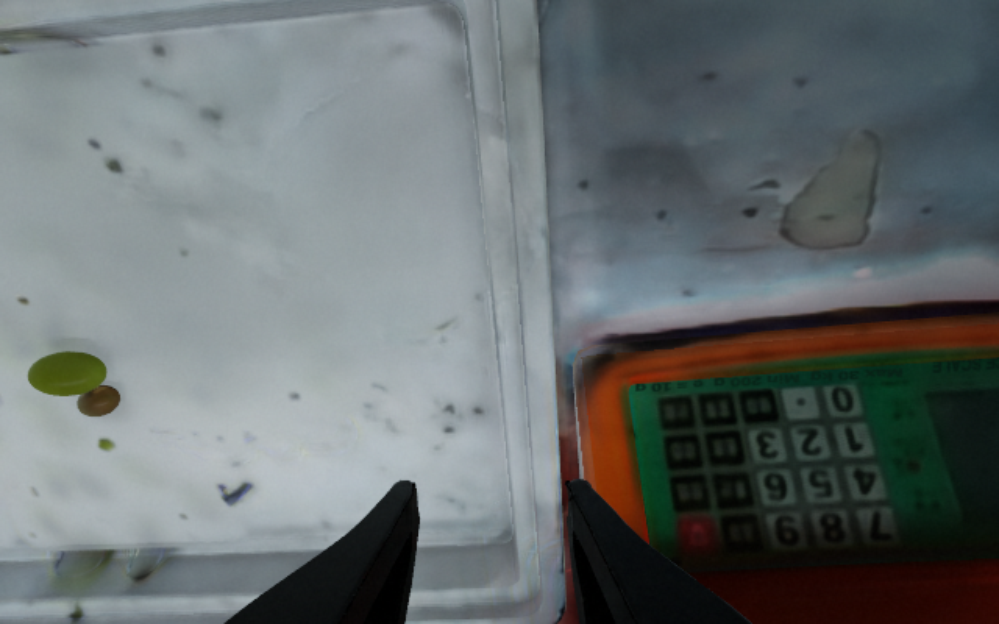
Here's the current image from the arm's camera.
To pick up the loose grape at (81, 379), how wide is it across (cm)? Tell me briefly.
2.0 cm wide.
Give me the range from the camera to the stray grape at (108, 400). Measure in cm. Answer in a sentence.
It's roughly 25.5 cm from the lens.
depth from camera for the loose grape at (81, 379)
Measure in cm. Answer in a sentence.
I'd say 24.3 cm.
